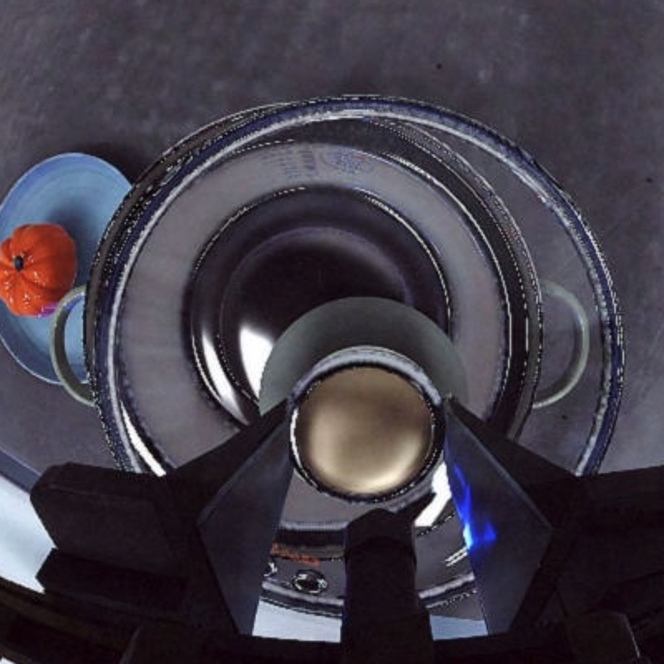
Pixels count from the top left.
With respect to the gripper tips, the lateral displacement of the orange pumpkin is 24 cm left.
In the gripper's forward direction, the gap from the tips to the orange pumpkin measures 15 cm.
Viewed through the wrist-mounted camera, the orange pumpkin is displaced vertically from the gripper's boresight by 3 cm up.
